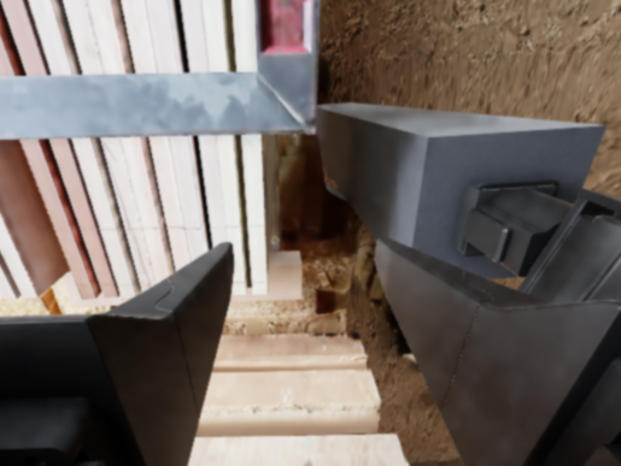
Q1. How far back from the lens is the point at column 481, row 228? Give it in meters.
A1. ~0.24 m

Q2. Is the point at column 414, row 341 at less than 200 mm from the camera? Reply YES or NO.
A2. YES

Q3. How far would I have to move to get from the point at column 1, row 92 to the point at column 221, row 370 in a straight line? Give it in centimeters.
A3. ~40 cm

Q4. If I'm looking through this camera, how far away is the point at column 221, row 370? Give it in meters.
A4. ~0.43 m

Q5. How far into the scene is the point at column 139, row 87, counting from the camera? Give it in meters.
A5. ~0.19 m

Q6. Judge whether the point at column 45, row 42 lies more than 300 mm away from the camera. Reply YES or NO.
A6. NO

